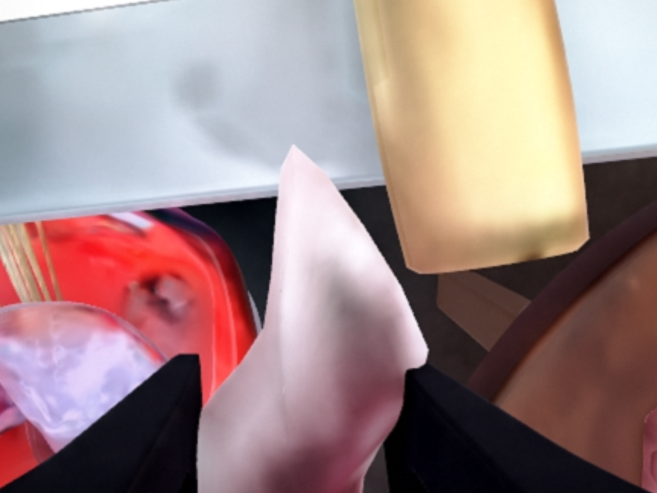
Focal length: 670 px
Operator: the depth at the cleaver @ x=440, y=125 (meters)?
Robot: 0.103 m
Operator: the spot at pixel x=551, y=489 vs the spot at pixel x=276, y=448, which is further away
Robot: The spot at pixel x=276, y=448
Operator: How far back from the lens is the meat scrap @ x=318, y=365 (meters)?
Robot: 0.074 m
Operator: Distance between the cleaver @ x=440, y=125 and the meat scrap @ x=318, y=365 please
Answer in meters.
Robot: 0.047 m
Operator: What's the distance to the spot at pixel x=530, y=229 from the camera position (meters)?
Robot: 0.102 m
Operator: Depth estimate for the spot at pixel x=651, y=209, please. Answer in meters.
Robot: 0.312 m
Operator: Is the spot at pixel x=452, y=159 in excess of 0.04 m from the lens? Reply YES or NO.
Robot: YES
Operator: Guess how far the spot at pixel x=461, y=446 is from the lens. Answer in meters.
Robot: 0.056 m
